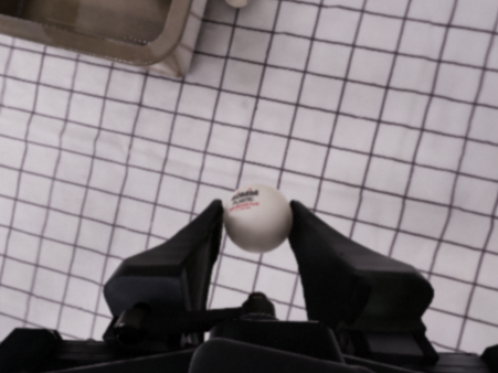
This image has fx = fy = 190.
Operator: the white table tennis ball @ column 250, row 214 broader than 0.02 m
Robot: Yes.
